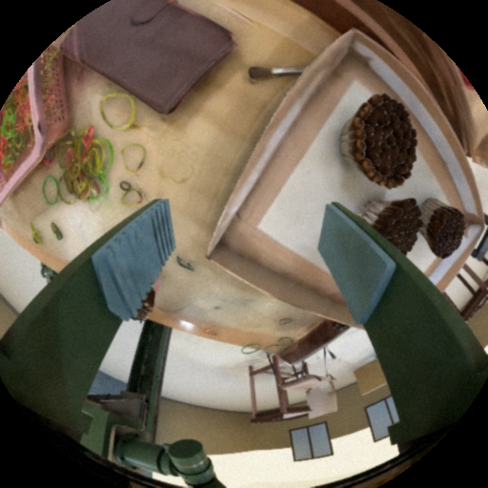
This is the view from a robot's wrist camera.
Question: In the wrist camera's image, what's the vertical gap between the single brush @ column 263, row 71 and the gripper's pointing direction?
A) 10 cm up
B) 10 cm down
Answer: A

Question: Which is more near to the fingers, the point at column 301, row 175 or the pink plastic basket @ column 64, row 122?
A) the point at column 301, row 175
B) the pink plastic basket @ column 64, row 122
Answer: A

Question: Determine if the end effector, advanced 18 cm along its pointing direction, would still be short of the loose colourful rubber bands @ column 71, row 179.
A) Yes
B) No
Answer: B

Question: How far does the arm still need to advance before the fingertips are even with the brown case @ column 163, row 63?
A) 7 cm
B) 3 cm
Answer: A

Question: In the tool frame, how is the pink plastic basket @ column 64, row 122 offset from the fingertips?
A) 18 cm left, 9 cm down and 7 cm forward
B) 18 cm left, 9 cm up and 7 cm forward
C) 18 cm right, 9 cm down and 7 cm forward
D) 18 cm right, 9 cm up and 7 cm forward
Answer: B

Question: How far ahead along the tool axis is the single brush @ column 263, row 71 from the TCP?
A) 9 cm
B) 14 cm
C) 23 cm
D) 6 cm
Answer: A

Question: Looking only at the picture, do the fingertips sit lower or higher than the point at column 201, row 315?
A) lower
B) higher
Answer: B

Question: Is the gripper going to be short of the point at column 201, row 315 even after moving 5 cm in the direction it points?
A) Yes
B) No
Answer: A

